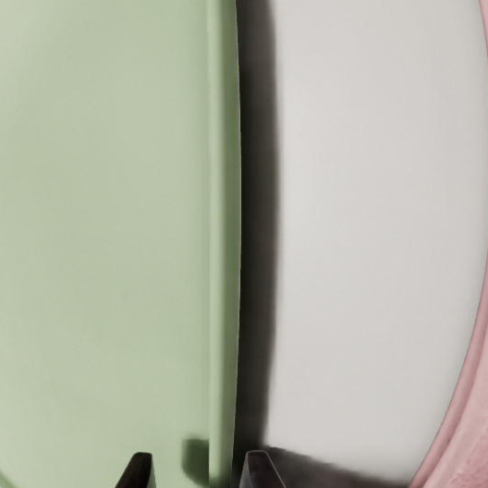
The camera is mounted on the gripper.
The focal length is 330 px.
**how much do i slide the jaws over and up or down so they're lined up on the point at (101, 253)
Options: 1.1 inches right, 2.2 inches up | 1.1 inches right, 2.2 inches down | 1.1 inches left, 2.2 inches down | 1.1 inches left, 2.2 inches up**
1.1 inches left, 2.2 inches up

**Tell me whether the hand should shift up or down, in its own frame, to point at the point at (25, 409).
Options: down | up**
down

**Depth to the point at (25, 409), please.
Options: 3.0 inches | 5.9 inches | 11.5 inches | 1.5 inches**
5.9 inches

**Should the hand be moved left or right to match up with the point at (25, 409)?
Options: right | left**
left

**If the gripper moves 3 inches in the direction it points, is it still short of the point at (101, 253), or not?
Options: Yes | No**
No

